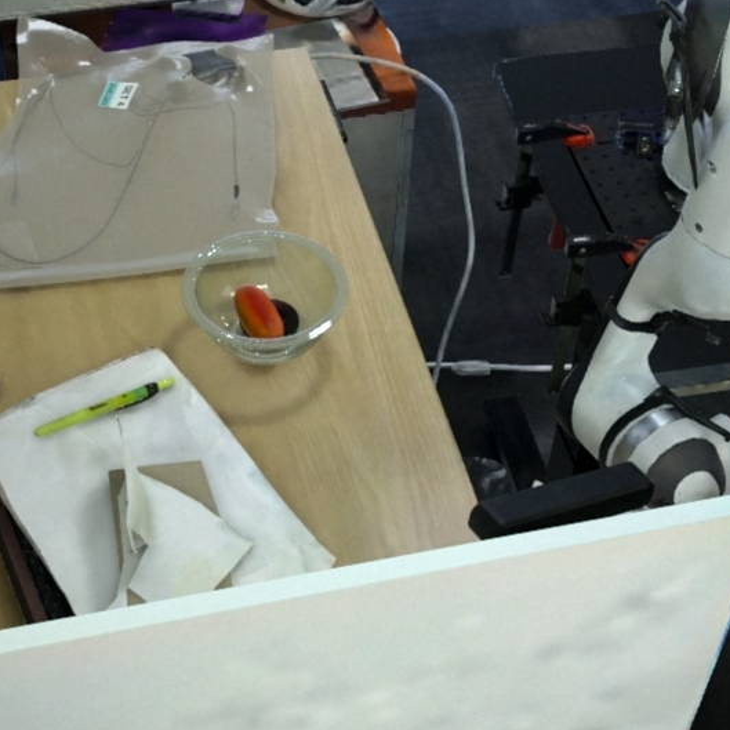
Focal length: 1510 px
Of the translucent plastic bag at (73, 145) and the yellow-green pen at (82, 416), the camera is closer to the yellow-green pen.
The distance separating the clear bowl at (260, 258) and the spot at (264, 446) is roughly 0.2 metres.
Along the optical axis, the clear bowl at (260, 258) is offset behind the crumpled white sheet at (158, 562) by 0.3 metres.
